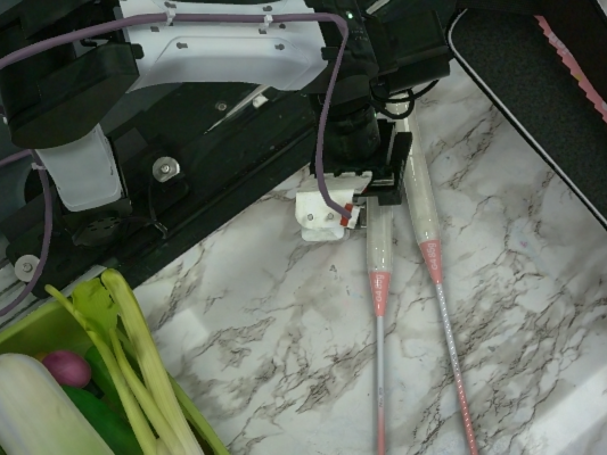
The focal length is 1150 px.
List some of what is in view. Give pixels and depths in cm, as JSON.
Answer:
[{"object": "celery", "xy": [161, 405], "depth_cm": 107.2}]

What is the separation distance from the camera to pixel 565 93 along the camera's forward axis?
1.123 metres

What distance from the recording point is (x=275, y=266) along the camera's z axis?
121.5 centimetres

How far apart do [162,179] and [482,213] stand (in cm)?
34.2

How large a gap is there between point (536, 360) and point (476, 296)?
3.48 inches

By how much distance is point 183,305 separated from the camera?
1210 millimetres

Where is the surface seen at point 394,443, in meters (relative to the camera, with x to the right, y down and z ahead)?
(0.092, 0.217, 1.160)

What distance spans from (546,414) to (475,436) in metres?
0.074

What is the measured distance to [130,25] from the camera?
81.6cm

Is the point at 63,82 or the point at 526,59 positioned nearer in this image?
the point at 63,82

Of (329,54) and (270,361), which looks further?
(270,361)

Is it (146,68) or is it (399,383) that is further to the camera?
(399,383)

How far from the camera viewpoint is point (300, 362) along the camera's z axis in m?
1.187

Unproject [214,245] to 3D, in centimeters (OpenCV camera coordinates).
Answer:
(-9.5, 1.9, 122.6)

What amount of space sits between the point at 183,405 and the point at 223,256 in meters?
0.187

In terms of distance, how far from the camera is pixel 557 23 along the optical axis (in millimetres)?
1096

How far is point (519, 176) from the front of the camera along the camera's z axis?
4.016 ft

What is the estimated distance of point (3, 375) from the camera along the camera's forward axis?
1.043 m
